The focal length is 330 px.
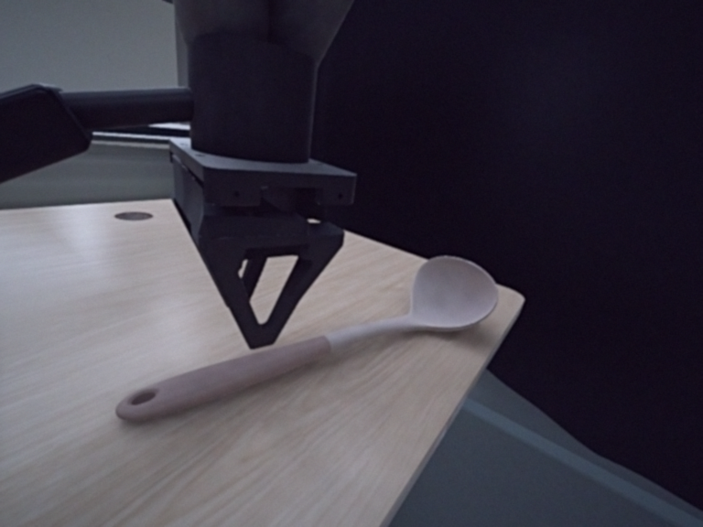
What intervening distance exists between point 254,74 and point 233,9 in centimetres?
2.2

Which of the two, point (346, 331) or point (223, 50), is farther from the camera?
point (346, 331)

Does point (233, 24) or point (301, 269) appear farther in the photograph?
point (301, 269)

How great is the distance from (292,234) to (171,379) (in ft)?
0.41

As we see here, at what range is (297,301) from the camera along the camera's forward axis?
0.588 ft

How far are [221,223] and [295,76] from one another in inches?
2.74

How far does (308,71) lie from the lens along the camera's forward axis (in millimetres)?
144

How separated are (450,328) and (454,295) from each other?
0.06 meters

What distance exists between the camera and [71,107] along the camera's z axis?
0.12 metres

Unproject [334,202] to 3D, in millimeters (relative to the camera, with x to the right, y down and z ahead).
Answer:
(-7, -27, 145)

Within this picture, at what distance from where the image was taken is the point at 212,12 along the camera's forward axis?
121mm

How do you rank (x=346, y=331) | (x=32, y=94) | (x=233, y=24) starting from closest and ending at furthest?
(x=32, y=94)
(x=233, y=24)
(x=346, y=331)

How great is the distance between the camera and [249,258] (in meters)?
0.15

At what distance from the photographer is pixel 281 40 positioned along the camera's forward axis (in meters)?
0.14

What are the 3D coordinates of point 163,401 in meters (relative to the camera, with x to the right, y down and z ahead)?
(-0.104, 0.076, 0.182)

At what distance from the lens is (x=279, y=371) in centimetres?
22.0

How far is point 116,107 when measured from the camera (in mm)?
126
